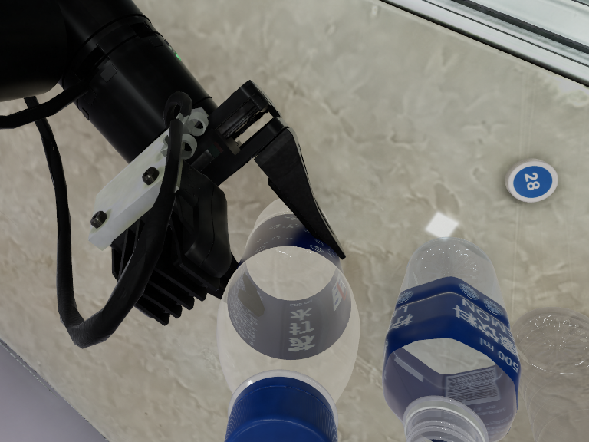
[INFO] depth at the clear bottle @ [297, 341]: 4.7 inches
[INFO] more distant: the spot at [420, 234] or the spot at [287, 235]: the spot at [420, 234]
[INFO] the spot at [147, 37] z-depth: 6.9 inches
[INFO] the spot at [90, 95] vs the spot at [508, 263] nearer camera: the spot at [90, 95]
